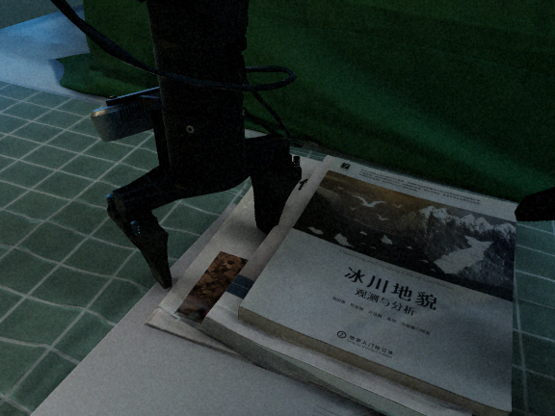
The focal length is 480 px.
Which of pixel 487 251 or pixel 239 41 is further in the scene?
pixel 487 251

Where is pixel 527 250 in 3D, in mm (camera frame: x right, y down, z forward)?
(251, 43, 477)

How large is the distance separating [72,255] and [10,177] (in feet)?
0.479

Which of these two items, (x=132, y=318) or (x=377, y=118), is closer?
(x=132, y=318)

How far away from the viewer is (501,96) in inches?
20.52

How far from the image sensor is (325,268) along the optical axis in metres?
0.386

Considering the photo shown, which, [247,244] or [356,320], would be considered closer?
[356,320]

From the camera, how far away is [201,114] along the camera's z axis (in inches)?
12.60

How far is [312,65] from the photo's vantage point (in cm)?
56.9

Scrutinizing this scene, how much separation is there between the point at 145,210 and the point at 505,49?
1.315 ft

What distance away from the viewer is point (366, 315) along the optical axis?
1.149ft

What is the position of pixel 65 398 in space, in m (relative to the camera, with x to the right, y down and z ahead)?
(-0.136, 0.122, 0.316)

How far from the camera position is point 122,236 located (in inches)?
17.66

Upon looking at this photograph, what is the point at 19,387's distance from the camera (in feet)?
1.059

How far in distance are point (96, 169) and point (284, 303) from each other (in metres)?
0.291

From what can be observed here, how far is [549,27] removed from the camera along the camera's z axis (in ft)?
1.553

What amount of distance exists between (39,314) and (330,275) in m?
0.223
